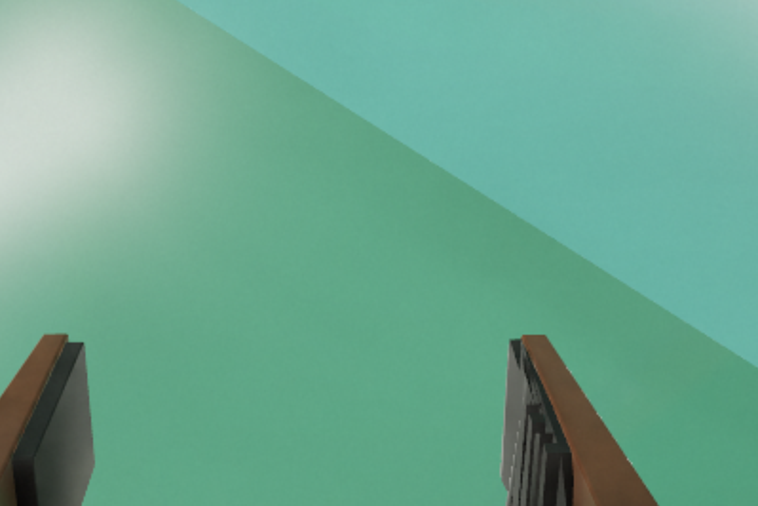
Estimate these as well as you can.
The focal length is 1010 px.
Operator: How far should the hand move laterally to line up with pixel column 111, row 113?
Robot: 61 millimetres left.
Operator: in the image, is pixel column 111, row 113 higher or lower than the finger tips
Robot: Higher.
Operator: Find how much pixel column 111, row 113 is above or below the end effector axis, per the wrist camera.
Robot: 9 millimetres up.
